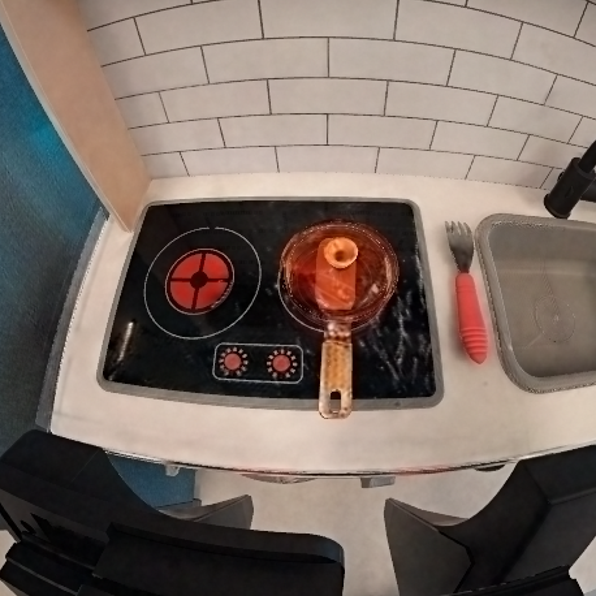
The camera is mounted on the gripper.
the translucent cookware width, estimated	83 mm
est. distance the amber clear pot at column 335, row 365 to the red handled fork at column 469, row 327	110 mm
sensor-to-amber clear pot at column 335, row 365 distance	229 mm
